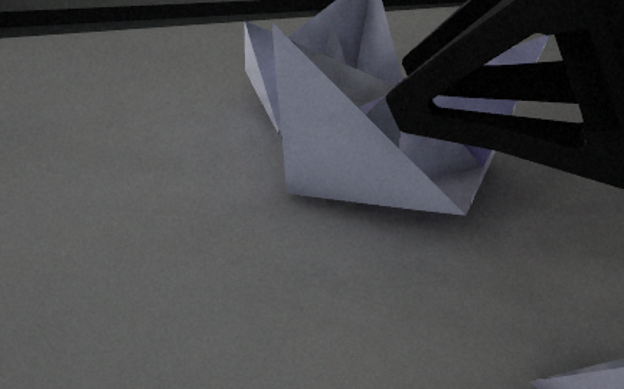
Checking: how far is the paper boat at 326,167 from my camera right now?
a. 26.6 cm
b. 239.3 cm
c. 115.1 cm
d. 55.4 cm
a
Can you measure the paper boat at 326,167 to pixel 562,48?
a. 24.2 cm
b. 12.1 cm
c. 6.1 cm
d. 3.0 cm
b
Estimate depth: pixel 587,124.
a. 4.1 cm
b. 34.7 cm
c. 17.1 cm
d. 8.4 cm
c
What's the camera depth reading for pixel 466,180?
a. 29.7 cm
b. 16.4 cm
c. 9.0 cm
a
